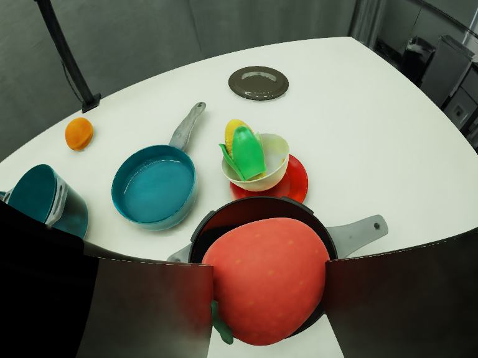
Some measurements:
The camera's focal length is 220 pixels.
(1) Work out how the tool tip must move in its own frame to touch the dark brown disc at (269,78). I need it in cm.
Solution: right by 4.5 centimeters / up by 10.7 centimeters / forward by 34.8 centimeters
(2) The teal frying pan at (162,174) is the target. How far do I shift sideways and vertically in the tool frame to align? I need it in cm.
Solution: left by 11.6 centimeters / down by 3.2 centimeters
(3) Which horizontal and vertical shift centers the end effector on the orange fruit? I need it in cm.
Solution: left by 28.1 centimeters / up by 2.9 centimeters
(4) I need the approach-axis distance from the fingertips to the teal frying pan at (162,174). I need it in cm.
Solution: 21.6 centimeters
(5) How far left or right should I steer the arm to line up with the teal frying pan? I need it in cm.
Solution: left by 11.6 centimeters
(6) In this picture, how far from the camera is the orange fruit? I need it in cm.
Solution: 31.3 centimeters
